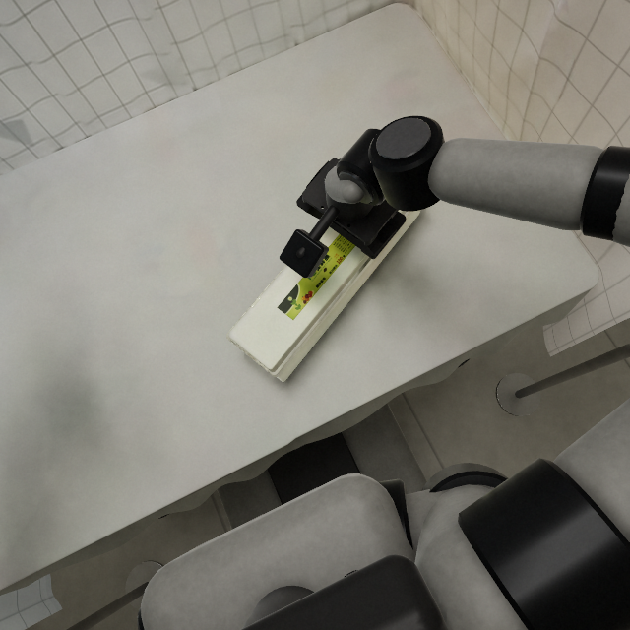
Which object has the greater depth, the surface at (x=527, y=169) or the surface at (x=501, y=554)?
surface at (x=527, y=169)
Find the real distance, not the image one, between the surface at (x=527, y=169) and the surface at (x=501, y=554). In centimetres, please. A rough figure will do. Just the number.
26
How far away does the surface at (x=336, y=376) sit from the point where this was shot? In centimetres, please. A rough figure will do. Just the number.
73
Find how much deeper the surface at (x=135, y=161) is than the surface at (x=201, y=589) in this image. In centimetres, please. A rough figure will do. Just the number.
50
